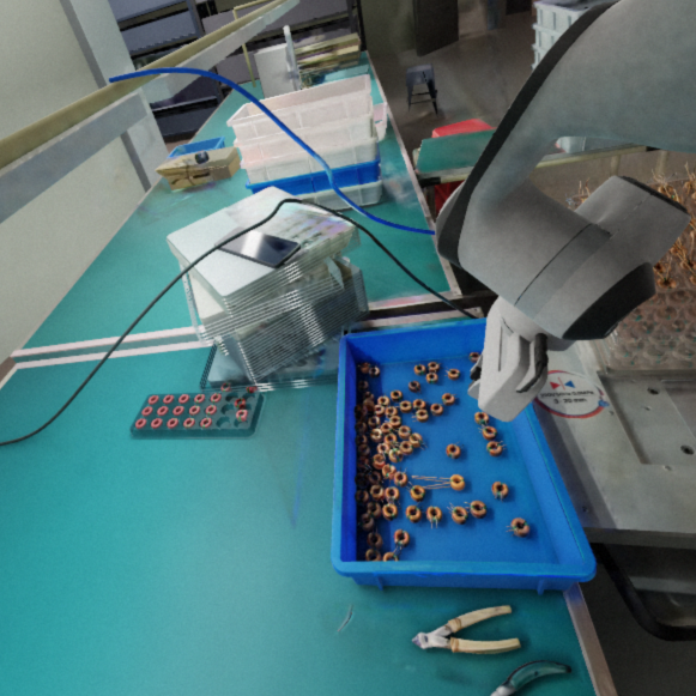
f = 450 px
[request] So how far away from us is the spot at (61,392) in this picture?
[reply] Approx. 103.0 cm
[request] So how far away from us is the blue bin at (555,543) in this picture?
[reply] Approx. 65.4 cm
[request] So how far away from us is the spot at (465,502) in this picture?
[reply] Approx. 69.9 cm
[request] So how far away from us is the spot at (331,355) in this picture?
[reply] Approx. 94.6 cm
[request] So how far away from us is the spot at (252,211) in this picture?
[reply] Approx. 101.5 cm
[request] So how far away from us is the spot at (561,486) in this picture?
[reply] Approx. 63.2 cm
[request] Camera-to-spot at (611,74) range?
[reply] Approx. 23.9 cm
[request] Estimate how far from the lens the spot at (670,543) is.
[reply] Approx. 69.5 cm
